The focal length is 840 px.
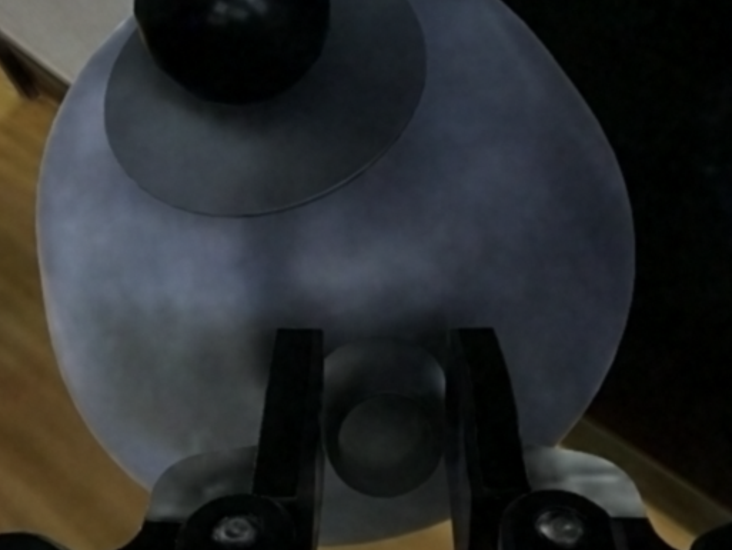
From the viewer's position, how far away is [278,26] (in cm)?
11.8

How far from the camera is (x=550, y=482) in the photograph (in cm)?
9.5

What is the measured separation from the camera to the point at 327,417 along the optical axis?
11.6cm

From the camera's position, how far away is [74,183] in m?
0.15

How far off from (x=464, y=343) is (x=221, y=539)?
0.05 m

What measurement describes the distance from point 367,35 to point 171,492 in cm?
8.3

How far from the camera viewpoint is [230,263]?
13.1 centimetres

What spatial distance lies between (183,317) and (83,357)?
0.102ft

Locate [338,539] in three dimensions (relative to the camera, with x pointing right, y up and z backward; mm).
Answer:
(-5, -51, -159)

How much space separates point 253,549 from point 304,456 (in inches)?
0.71

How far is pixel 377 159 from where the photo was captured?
5.12 inches

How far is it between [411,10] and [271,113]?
0.03 meters

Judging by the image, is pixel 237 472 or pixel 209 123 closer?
pixel 237 472

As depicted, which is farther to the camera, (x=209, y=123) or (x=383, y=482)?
(x=209, y=123)

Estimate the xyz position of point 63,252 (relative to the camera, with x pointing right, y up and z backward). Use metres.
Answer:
(-0.053, 0.004, -0.147)

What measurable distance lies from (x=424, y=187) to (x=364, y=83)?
2.0 centimetres

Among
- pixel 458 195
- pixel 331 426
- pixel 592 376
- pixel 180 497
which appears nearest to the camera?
pixel 180 497

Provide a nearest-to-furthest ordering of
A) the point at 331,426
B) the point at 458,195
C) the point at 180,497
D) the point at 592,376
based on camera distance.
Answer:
the point at 180,497 < the point at 331,426 < the point at 458,195 < the point at 592,376

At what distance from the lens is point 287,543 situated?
79mm

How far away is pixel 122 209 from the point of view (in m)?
0.14

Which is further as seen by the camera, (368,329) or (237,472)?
(368,329)

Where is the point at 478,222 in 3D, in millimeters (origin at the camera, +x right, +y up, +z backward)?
(18, 8, -134)

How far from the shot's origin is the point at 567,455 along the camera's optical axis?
0.10 m
